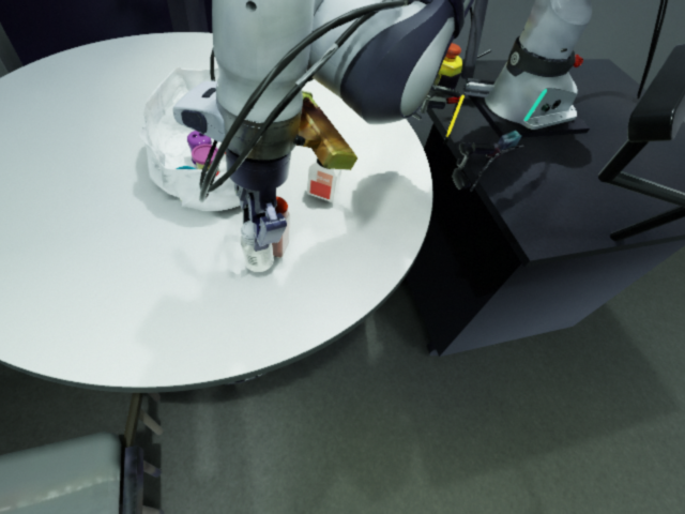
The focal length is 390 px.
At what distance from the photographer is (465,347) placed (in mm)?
1277

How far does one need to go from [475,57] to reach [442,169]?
0.950 feet

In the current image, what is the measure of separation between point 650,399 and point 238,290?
1.57 meters

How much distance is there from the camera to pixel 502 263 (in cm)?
91.2

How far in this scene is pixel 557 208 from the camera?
0.77m

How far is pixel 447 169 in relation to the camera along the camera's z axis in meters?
1.08

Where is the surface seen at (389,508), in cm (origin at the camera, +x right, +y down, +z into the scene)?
(13.2, 71.3, 110.3)

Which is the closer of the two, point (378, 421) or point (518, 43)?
point (518, 43)

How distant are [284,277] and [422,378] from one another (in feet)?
2.84

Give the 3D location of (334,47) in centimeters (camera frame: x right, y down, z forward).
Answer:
(-0.7, -17.3, 32.1)

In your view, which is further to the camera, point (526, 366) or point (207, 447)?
point (526, 366)

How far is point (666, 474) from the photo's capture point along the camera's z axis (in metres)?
1.26

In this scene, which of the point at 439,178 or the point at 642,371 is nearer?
the point at 439,178

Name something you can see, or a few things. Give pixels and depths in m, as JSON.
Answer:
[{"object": "white bottle", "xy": [265, 256], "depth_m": 0.594}]

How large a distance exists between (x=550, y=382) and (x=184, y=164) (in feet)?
4.54

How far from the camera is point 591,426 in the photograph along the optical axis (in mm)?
1320

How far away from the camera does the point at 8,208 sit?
0.67 m

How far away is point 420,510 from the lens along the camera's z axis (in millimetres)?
1110
